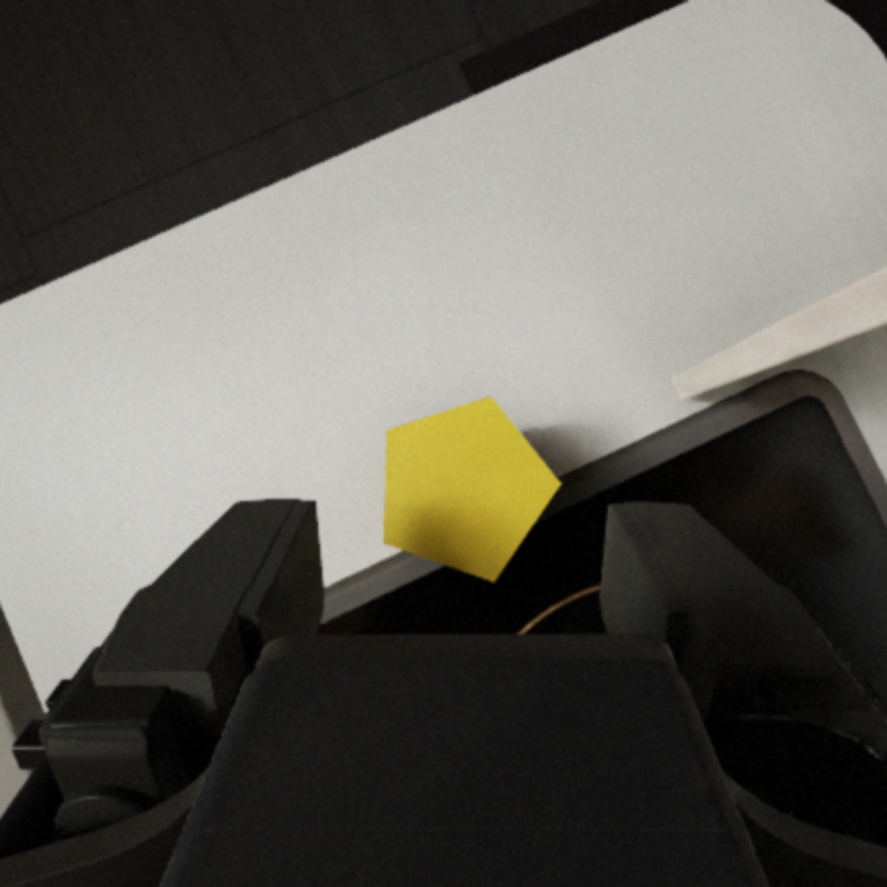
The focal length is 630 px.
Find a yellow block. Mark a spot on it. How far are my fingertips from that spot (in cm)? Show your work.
Where the fingertips would meet: at (463, 547), depth ≈ 11.3 cm
Yellow block: at (463, 463), depth ≈ 13.7 cm
Forward = object depth - fingertip depth = 13.7 - 11.3 = 2.4 cm
Right of the fingertips ≈ 0.0 cm
Down from the fingertips ≈ -1.4 cm
Distance = √(forward² + right² + down²) = √(2.4² + 0.0² + (-1.4)²) = 2.8 cm
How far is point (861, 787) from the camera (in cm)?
6.0
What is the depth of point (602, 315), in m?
0.181
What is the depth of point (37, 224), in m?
0.751
